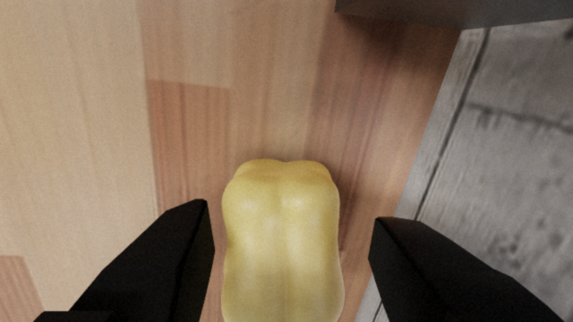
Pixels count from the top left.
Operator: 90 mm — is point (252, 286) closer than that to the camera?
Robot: yes
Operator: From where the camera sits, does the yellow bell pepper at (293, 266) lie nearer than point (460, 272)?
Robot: no
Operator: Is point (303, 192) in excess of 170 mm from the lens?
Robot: no
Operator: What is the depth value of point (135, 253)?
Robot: It's 56 mm away.
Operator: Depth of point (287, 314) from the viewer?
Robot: Approximately 76 mm.
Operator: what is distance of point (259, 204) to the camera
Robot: About 67 mm from the camera.
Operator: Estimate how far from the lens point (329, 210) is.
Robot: The depth is 70 mm.
